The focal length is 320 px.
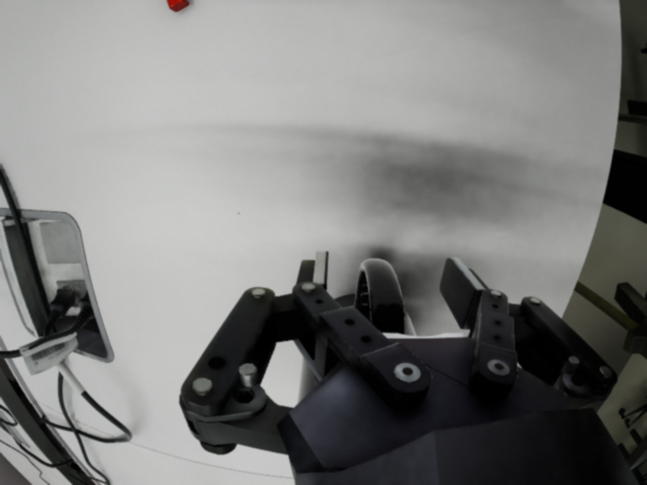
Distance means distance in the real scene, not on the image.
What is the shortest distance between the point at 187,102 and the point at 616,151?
489 mm

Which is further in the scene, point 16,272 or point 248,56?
point 16,272

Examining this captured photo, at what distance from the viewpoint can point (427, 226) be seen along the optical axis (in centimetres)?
19.7

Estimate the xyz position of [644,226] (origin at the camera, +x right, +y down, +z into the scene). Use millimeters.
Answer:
(1506, -73, 929)

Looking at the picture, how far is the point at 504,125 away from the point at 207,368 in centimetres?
20.6

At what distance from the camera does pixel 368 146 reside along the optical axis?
0.179 meters

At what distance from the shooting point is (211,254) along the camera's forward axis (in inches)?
8.19

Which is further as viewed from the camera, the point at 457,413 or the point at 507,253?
the point at 507,253

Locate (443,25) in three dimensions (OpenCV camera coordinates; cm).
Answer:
(7.2, -13.1, 14.9)

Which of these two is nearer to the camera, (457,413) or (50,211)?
(457,413)

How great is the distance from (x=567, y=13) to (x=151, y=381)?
47.8 cm

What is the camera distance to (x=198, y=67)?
16.2cm

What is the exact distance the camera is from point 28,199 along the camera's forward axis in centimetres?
19.3

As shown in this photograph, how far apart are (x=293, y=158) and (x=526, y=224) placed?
0.169 m

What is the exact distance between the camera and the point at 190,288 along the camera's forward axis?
0.219 meters

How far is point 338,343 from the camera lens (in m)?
0.087

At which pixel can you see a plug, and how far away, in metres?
(59,306), 0.241 metres

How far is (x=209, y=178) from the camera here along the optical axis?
0.618 ft
